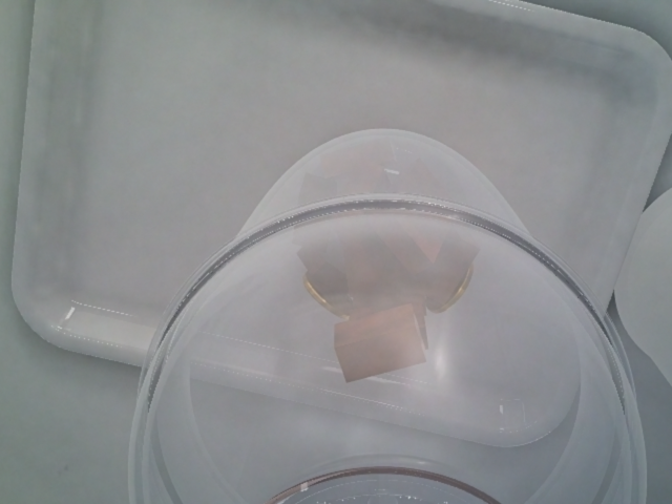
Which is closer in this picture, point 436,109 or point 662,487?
point 436,109

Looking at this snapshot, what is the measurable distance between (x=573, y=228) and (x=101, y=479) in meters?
0.243

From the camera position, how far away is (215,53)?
0.267 m

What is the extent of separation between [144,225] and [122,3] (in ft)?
0.283

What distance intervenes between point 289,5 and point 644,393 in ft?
0.721

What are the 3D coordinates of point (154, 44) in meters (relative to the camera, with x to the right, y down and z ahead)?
(-0.069, -0.079, 0.268)

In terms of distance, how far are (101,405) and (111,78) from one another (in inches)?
5.77

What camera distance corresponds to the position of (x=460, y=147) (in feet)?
0.892

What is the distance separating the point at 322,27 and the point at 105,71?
0.283 ft

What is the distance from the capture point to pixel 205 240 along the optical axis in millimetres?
290

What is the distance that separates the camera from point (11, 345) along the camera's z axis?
12.33 inches

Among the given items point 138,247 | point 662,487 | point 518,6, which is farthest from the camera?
point 662,487

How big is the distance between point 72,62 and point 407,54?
0.418ft

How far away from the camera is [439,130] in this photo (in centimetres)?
27.1

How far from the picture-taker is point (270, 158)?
278 millimetres

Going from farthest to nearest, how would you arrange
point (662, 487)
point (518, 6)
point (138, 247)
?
point (662, 487) → point (138, 247) → point (518, 6)

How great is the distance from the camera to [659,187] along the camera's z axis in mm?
274

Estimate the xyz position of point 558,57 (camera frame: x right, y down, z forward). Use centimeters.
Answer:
(8.3, -7.2, 25.7)

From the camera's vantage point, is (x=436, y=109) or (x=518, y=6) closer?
(x=518, y=6)

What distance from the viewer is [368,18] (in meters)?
0.259

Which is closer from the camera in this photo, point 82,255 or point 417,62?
point 417,62

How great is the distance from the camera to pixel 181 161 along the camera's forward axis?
28.1cm

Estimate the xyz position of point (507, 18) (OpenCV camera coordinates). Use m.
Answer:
(0.061, -0.083, 0.246)
